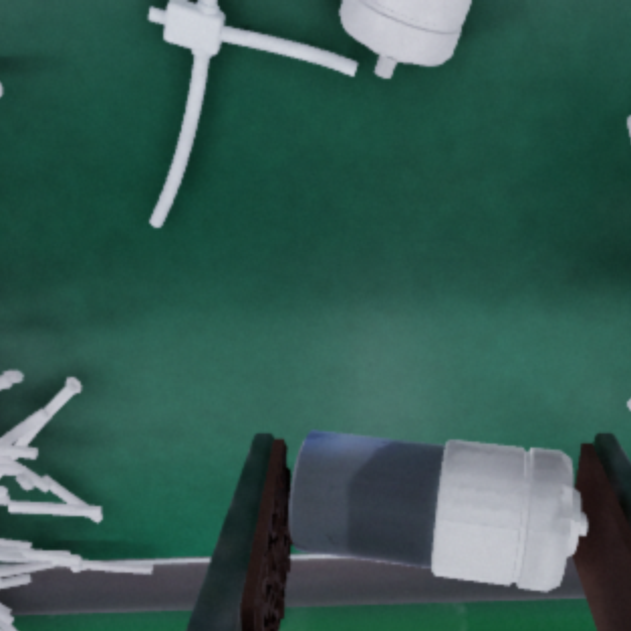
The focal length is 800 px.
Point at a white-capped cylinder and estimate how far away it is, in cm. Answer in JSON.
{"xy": [432, 500], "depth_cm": 14.7}
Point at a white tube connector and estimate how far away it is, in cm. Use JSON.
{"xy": [186, 29], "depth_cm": 18.9}
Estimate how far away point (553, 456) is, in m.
0.151
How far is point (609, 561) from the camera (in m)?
0.138
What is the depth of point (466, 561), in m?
0.147
